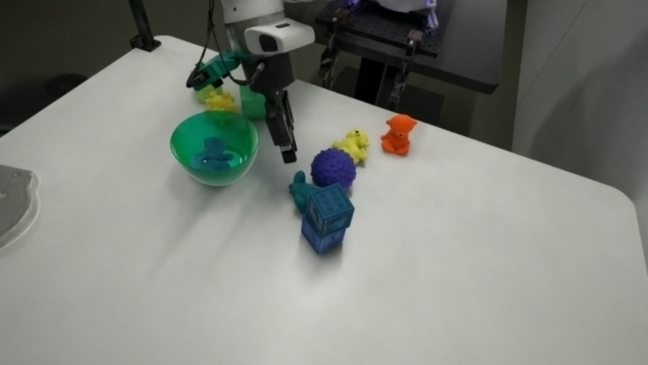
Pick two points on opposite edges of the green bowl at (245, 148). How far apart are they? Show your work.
Real size: about 15.1 cm
Edge pixels: (170, 148), (257, 148)
Apparent size = 257 - 170 = 87 px
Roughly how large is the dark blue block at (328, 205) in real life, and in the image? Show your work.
Real size: about 7.5 cm
Edge pixels: (322, 187), (338, 231)
Apparent size = sqrt((338 - 322)^2 + (231 - 187)^2) = 47 px
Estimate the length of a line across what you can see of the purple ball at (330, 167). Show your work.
Real size: about 8.1 cm
Edge pixels: (311, 165), (355, 170)
Apparent size = sqrt((355 - 311)^2 + (170 - 165)^2) = 44 px
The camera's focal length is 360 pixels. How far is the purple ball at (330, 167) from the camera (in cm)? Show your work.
Distance = focal length * real size / apparent size = 360 * 8.1 / 44 = 66.3 cm
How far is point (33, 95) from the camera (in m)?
1.665
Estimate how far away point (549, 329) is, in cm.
55.8
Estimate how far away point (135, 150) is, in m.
0.699
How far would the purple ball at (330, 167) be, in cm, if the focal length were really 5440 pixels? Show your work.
Distance = focal length * real size / apparent size = 5440 * 8.1 / 44 = 1001.5 cm
